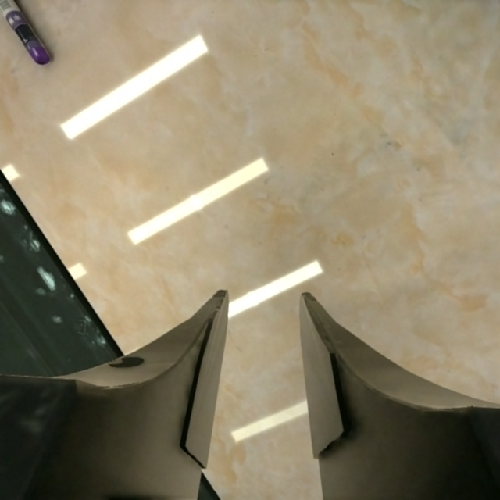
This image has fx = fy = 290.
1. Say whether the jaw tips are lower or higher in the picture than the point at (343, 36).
Lower
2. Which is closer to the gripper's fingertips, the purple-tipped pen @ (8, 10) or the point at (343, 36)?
The point at (343, 36)
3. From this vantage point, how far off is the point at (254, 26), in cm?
Approx. 19 cm
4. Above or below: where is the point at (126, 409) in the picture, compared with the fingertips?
Below
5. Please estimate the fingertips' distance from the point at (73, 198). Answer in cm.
Approx. 18 cm
